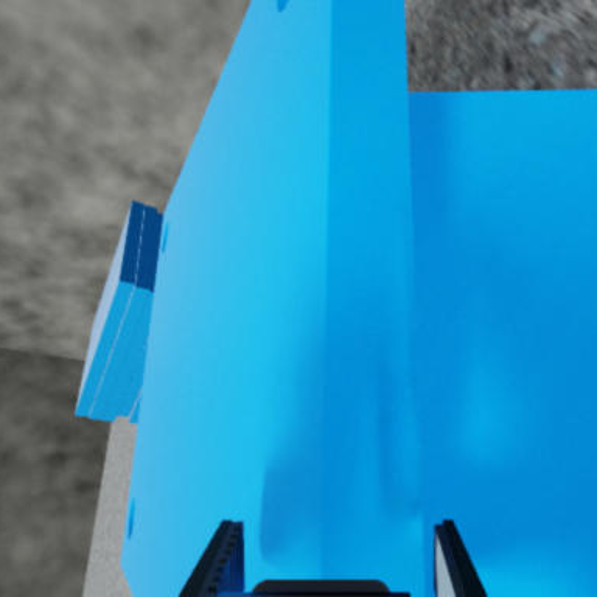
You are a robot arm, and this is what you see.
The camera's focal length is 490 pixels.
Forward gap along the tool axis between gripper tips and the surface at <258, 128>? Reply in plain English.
Measured along the approach axis, the fingertips are short of the surface at <258, 128> by 11.7 cm.

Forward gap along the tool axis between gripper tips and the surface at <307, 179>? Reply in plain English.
Measured along the approach axis, the fingertips are short of the surface at <307, 179> by 3.6 cm.

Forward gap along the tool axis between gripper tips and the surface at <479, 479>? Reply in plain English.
Measured along the approach axis, the fingertips are short of the surface at <479, 479> by 1.1 cm.

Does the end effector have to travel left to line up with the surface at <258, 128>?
Yes.

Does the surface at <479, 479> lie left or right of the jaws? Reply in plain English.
To bring the tool in line with the surface at <479, 479>, nudge it right.

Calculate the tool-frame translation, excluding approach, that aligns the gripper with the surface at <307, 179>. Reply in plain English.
In the gripper's own frame, pointing the fingers straight at the surface at <307, 179> calls for a shift of 1.3 cm to the left and 13.0 cm up.

